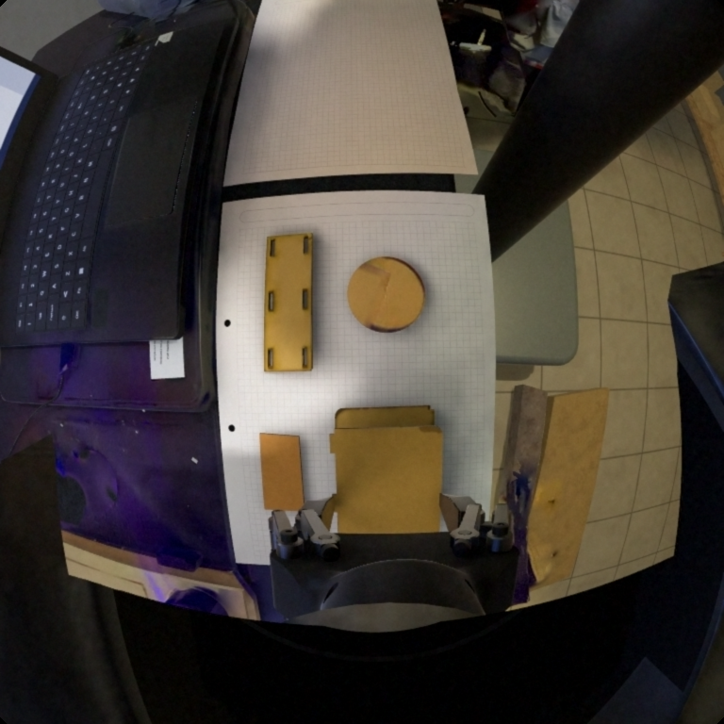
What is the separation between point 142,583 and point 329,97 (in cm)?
49.3

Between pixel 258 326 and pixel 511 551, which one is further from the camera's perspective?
pixel 258 326

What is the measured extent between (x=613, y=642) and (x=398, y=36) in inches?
16.91

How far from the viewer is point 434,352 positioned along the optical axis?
0.25 m

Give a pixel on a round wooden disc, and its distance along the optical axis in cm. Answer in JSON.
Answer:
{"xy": [389, 297], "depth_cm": 24.7}

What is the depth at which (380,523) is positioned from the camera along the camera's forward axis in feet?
0.71

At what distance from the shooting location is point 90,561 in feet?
0.82

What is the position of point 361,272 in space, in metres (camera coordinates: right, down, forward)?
(0.000, -0.064, 0.247)

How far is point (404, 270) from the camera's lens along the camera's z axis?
9.70 inches

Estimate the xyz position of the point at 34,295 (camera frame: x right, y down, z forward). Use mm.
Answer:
(-306, -62, 221)

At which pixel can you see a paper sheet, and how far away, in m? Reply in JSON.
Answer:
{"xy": [322, 95], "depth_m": 0.253}

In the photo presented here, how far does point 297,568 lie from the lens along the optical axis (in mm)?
102

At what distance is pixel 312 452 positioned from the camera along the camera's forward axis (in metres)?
0.25

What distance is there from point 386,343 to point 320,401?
6.3 centimetres

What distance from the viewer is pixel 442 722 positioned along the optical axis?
0.42 inches

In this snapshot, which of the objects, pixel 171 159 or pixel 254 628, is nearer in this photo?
pixel 254 628

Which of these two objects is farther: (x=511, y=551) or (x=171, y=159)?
(x=171, y=159)

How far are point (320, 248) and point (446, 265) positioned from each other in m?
0.10

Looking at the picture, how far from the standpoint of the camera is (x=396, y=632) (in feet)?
0.04
